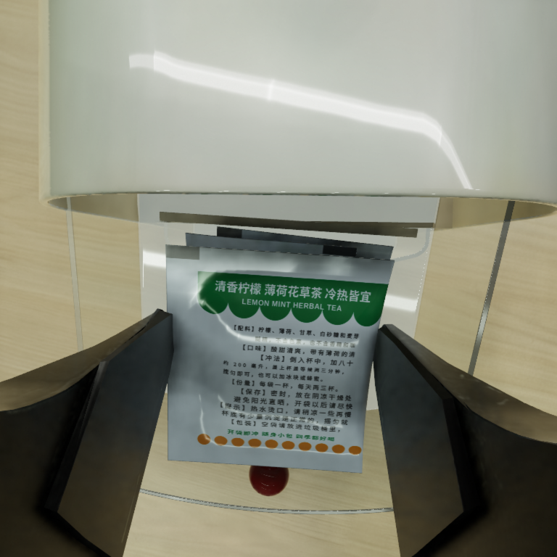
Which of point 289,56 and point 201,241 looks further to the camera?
point 201,241

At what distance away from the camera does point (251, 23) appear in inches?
3.04

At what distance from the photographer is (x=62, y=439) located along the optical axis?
3.18 inches

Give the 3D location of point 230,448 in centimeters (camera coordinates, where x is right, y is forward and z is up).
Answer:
(-1.7, 16.0, -5.9)

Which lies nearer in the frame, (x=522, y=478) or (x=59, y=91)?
(x=522, y=478)

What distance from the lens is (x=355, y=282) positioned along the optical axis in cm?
14.0

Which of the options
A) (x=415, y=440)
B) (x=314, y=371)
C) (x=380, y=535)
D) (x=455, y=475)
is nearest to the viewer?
(x=455, y=475)

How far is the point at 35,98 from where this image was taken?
11.36 inches

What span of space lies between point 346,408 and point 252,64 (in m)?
0.110

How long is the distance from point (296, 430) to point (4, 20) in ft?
1.004

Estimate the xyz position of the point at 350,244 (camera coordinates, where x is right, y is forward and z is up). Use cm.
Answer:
(2.8, 17.6, 1.3)

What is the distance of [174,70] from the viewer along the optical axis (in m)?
0.078

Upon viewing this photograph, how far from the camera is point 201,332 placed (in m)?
0.146

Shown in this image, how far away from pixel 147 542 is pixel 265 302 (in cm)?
24.9

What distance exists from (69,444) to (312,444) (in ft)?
0.308

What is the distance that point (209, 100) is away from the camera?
0.257 feet

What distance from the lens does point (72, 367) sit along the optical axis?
0.304 feet
